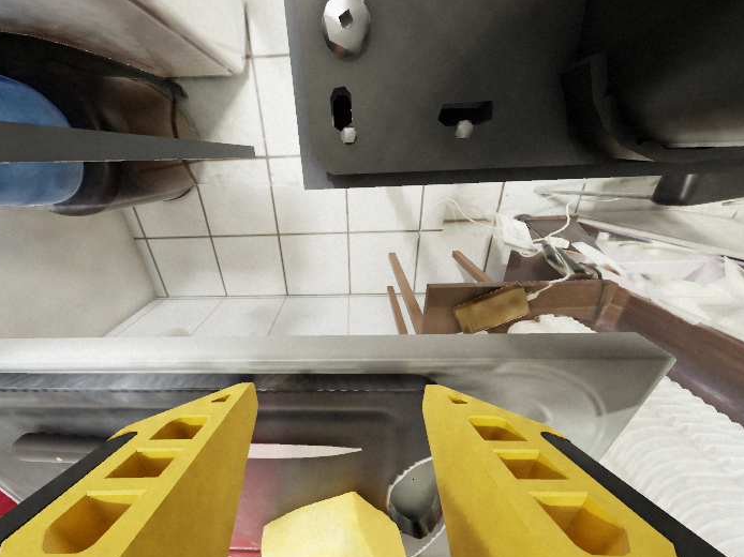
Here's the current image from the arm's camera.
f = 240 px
1. Along the approach direction, how far is the point at (445, 90) past the fingertips? (Unit: mm) Return JSON.
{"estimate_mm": 10}
2. Along the approach direction, how far is the point at (56, 434) past the fingertips? (Unit: mm) Return JSON.
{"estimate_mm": 34}
3. Along the approach direction, how far is the point at (506, 42) past the fingertips? (Unit: mm) Return JSON.
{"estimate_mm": 8}
4. Should the end effector go left or right so it's aligned with the point at (56, 434)? Return JSON.
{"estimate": "left"}
5. Do the fingers need to come up or go down in the wrist cam's view to aim at the point at (56, 434)? Return JSON.
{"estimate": "down"}
